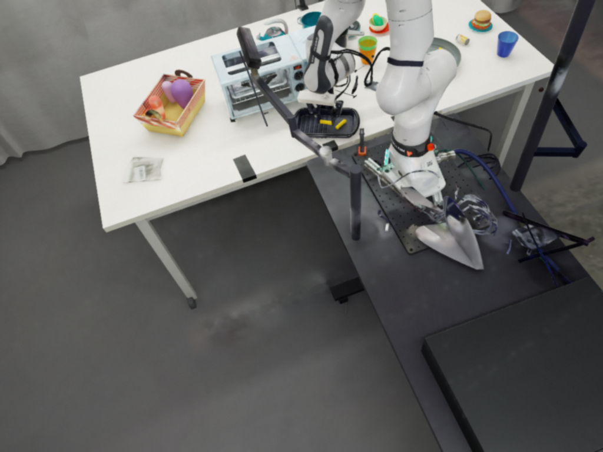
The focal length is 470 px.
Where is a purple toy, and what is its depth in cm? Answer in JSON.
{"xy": [182, 90], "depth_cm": 181.8}
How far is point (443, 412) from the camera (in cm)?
116.2
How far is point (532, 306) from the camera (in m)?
1.20
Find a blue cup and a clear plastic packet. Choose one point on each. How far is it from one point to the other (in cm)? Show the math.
Blue cup: pixel (504, 49), depth ≈ 187.5 cm
Clear plastic packet: pixel (132, 172), depth ≈ 175.3 cm
Difference in the image plane ≈ 153.9 cm
Depth difference = 187.5 - 175.3 = 12.2 cm
Straight-line distance = √(difference in the image plane² + depth difference²) = √(153.9² + 12.2²) = 154.4 cm
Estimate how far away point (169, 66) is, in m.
2.10
